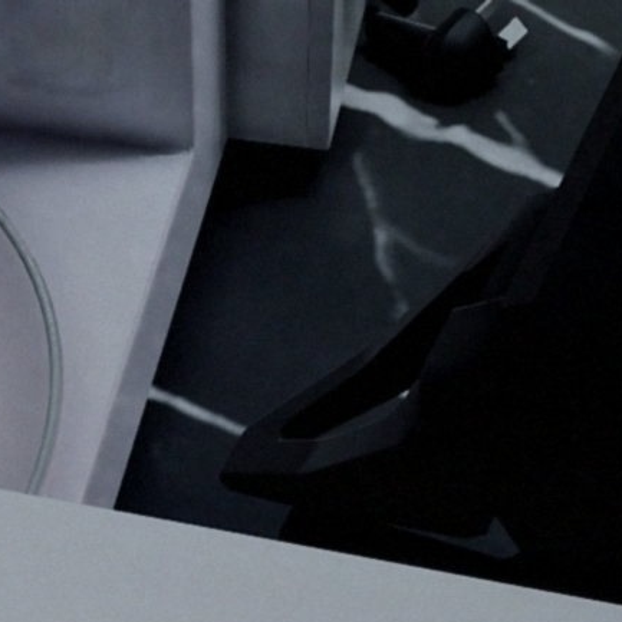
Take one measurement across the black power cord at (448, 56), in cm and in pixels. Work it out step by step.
True span ~ 2.4 cm
Edge pixels: (444, 19), (452, 93)
Span in pixels = sqrt((452 - 444)**2 + (93 - 19)**2) = 74 px
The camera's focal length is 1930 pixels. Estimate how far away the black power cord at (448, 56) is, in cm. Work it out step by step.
Distance from the camera = focal length * true span / span in pixels = 1930 * 2.4 / 74 = 62.6 cm
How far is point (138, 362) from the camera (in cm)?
50.3
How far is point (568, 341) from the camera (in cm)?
27.0
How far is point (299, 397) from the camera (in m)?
0.363
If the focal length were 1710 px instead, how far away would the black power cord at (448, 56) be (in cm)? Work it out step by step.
Distance from the camera = focal length * true span / span in pixels = 1710 * 2.4 / 74 = 55.5 cm
